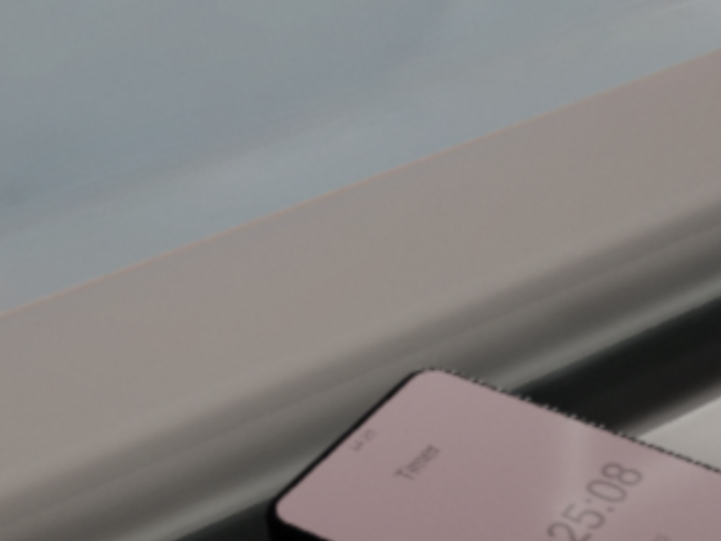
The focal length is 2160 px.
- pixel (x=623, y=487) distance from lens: 501 mm
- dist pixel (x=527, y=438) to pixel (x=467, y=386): 25 mm
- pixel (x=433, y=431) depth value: 518 mm
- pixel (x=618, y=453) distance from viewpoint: 512 mm
